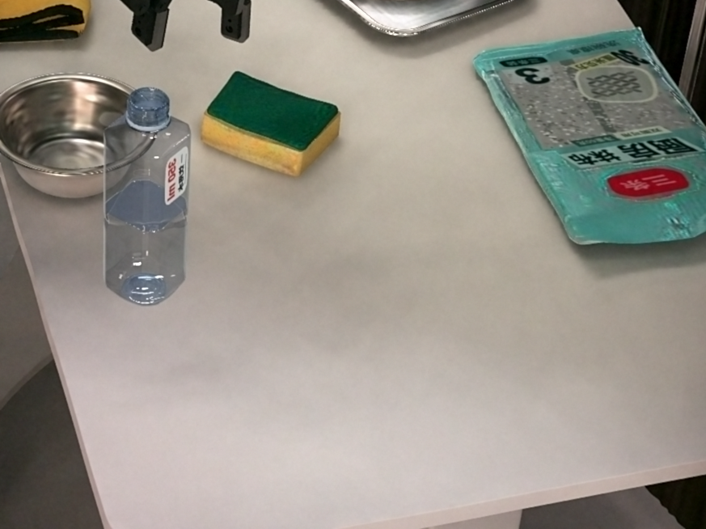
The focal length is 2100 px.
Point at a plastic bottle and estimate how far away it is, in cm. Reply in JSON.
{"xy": [145, 159], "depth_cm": 148.9}
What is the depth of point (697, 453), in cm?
153.2
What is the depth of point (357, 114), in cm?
180.3
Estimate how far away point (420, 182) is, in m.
1.74
